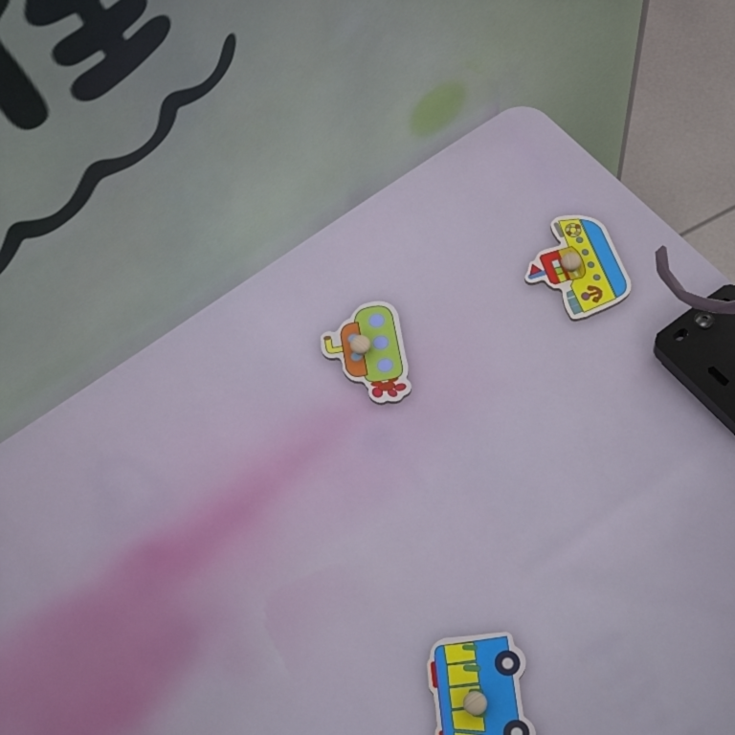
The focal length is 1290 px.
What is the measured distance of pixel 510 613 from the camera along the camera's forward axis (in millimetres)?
730

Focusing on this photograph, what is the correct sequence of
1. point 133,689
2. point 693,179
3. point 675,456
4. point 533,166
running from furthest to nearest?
point 693,179
point 533,166
point 675,456
point 133,689

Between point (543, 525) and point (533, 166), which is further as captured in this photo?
point (533, 166)

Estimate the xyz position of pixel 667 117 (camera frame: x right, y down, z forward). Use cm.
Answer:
(42.7, -35.6, 184.0)

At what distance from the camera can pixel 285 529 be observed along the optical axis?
2.510ft

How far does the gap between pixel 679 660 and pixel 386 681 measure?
16.2 centimetres

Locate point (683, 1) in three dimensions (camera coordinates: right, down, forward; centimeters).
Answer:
(47.6, -55.1, 194.7)

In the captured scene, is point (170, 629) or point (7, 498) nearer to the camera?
point (170, 629)

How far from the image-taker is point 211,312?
845 millimetres

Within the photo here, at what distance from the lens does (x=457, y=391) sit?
80.3 cm

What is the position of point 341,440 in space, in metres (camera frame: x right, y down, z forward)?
(-0.016, 0.045, 0.792)

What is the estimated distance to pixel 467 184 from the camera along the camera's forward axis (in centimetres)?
88.2

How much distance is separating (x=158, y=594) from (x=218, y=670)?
0.194ft

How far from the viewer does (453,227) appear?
0.865 meters

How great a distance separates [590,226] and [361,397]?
0.635ft

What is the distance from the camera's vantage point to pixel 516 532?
2.474 feet

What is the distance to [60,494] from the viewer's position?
2.582ft

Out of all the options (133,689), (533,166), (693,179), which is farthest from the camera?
(693,179)

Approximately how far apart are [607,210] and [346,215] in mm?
174

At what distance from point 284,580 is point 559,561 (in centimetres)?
15.9

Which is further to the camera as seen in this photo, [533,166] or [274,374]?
[533,166]

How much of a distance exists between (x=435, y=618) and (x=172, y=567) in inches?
6.19

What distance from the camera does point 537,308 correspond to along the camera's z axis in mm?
829
